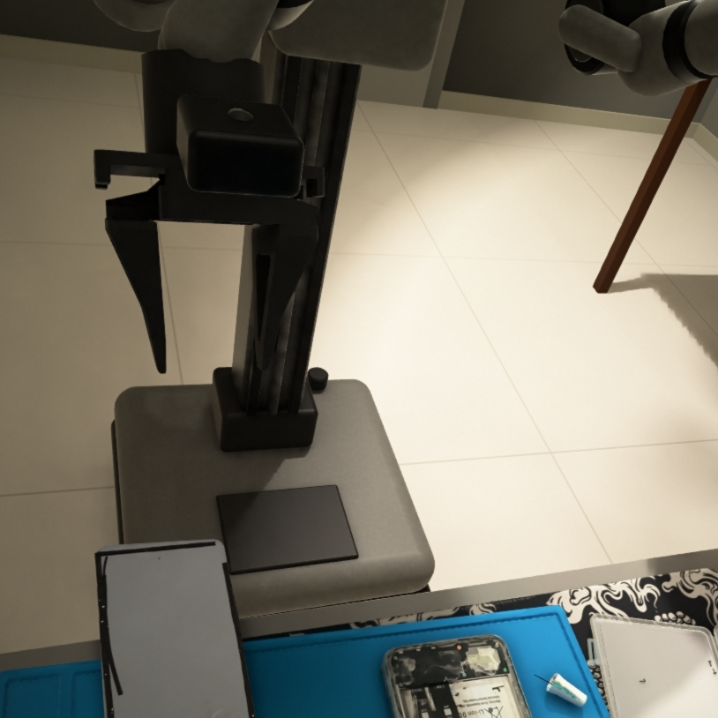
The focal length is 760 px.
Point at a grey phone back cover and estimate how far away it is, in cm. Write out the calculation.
Position in the image: (157, 631)
Edges: (103, 691), (249, 683)
Apparent size = √((249 − 103)² + (691 − 683)²) = 146 px
Real size ≈ 7.2 cm
Depth = focal length × real size / apparent size = 760 × 7.2 / 146 = 37.5 cm
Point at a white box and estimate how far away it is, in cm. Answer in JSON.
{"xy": [691, 717], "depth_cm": 46.0}
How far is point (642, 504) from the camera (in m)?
1.740
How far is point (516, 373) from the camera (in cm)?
197.1
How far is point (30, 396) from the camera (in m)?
1.524
